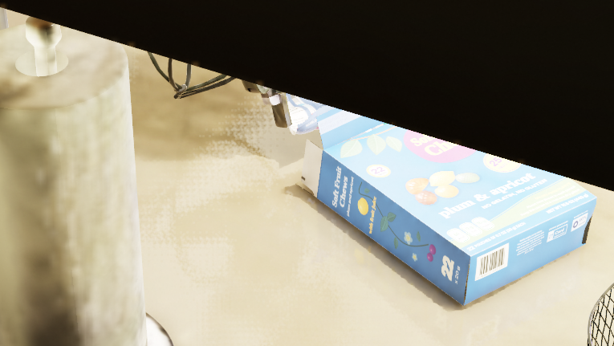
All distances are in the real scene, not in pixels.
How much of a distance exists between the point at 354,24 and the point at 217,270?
641 millimetres

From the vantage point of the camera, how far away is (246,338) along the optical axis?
1.297 metres

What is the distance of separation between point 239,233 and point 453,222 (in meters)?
0.217

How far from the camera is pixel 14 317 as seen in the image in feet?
3.803

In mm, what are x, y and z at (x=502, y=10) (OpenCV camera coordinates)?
(98, -81, 723)

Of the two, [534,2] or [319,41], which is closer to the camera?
[534,2]

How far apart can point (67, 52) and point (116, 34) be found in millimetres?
256

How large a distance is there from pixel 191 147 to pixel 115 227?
43.1cm

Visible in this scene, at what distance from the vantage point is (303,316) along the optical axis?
4.346 ft

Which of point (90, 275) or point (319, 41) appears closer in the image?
point (319, 41)

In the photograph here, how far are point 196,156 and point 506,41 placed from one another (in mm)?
838

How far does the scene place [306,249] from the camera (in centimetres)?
140.9

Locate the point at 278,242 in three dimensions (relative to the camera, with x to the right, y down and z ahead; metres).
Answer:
(-0.028, 0.068, 1.417)

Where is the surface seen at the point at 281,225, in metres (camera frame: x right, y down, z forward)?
(-0.026, 0.052, 1.441)

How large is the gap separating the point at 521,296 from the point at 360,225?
0.573 ft

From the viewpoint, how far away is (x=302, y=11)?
0.781 meters

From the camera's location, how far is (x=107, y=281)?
114.7cm

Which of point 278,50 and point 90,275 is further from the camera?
point 90,275

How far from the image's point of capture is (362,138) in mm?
1466

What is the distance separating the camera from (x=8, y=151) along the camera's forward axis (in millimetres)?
1059

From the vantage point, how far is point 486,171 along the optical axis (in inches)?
56.44

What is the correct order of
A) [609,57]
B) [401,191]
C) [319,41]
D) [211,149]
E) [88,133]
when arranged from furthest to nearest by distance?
[211,149], [401,191], [88,133], [319,41], [609,57]

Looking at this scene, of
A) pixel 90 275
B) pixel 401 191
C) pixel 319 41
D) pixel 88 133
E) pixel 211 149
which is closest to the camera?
pixel 319 41
